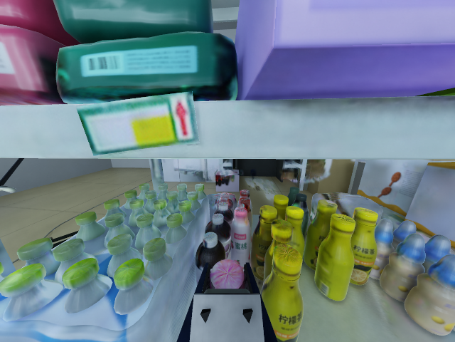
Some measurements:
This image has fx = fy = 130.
Please report the left/right offset of the yellow tea bottle at x=335, y=275 from the gripper. (Unit: centimeters)
Right: 25.1 cm

Tell me the distance between the camera and the yellow tea bottle at x=335, y=275. (Unit: centimeters)
Roughly 30.9 cm

